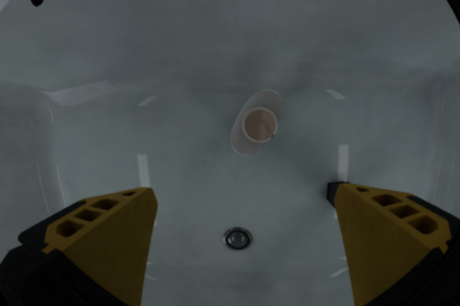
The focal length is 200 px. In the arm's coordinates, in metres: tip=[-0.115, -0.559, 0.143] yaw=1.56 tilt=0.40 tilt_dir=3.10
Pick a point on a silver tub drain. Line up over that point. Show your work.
Silver tub drain: at (233, 241)
Spot straight below the gripper: (244, 155)
Error right in the image ≈ -0.032 m
Error up in the image ≈ -0.227 m
Image right, in the arm's axes = (cos(yaw), sin(yaw)) = (cos(1.56), sin(1.56)) = (0.011, 1.000)
Image up, in the arm's axes = (-sin(yaw), cos(yaw)) = (-1.000, 0.011)
Move = error right * image right + error up * image up = -0.032 * (0.011, 1.000) + (-0.227) * (-1.000, 0.011) = (0.227, -0.034) m
Goal = tip + move = (-0.115, -0.559) + (0.227, -0.034) = (0.112, -0.593) m
Length of the move = sqrt(0.227^2 + (-0.034)^2) = 0.230 m
Already lined up (within 0.02 m)? 0.230 >= 0.02, so no
